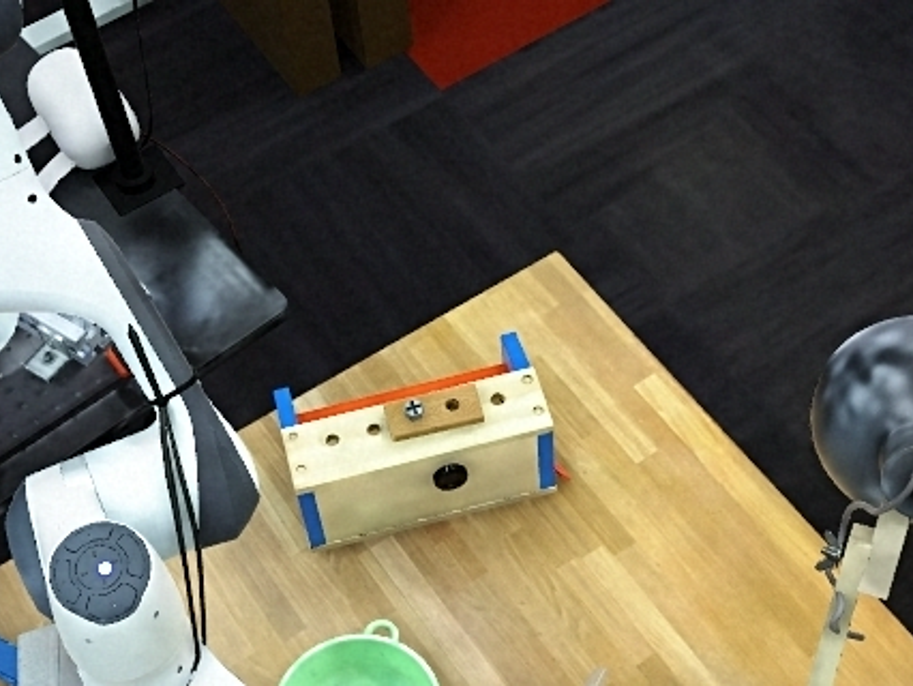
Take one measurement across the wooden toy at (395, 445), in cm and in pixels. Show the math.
Real size ≈ 24.8 cm
Opposite edges: (291, 472), (548, 408)
Apparent size = √((548 - 291)² + (472 - 408)²) = 265 px
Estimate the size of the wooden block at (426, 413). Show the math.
Real size ≈ 8.8 cm
Opposite edges: (387, 422), (480, 402)
Apparent size = √((480 - 387)² + (422 - 402)²) = 95 px
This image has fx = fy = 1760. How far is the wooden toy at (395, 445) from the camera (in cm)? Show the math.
Depth = focal length × real size / apparent size = 1760 × 24.8 / 265 = 164.7 cm
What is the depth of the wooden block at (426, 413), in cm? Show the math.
Depth = focal length × real size / apparent size = 1760 × 8.8 / 95 = 163.0 cm
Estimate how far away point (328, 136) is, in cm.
308.1
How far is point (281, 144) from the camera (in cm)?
308.0
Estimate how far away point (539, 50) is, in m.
3.16
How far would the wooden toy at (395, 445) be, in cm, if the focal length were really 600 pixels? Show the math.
Depth = focal length × real size / apparent size = 600 × 24.8 / 265 = 56.2 cm
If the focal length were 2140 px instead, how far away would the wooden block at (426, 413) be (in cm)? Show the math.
Depth = focal length × real size / apparent size = 2140 × 8.8 / 95 = 198.2 cm
